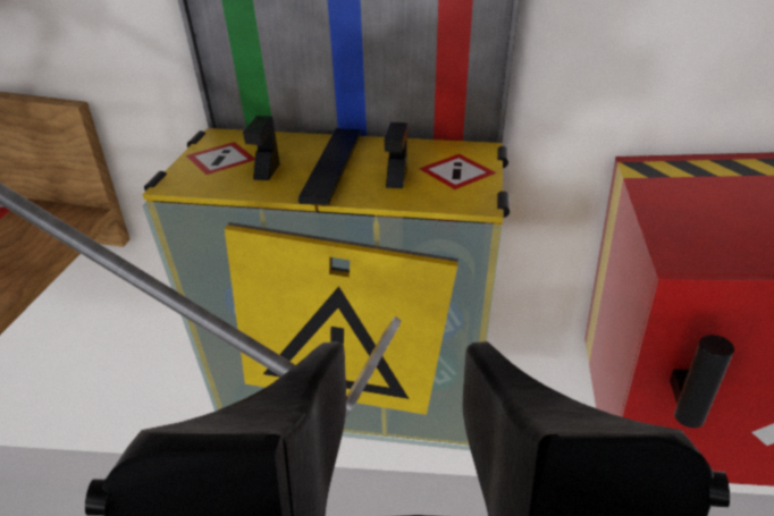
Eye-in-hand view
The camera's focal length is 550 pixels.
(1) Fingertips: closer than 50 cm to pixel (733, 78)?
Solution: yes
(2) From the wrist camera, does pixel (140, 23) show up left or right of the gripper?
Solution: left
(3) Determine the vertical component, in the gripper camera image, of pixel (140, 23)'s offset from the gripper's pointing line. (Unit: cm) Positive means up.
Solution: +9.1
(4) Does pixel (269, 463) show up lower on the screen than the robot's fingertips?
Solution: yes
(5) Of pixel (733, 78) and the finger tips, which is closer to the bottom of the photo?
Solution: the finger tips
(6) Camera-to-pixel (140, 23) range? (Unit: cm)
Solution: 29.0
